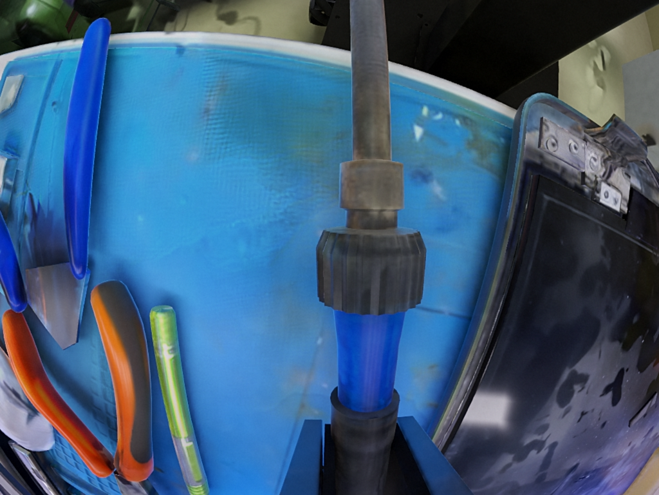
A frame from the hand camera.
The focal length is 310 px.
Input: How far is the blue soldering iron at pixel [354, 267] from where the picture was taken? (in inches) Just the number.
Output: 1.7
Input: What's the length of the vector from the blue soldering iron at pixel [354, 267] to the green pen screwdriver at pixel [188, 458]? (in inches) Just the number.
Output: 4.1
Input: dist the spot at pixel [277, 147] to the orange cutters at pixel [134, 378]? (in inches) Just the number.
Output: 3.3
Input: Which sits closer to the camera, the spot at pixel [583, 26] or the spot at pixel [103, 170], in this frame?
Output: spot at pixel [103, 170]
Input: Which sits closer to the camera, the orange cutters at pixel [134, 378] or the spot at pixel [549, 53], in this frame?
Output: orange cutters at pixel [134, 378]
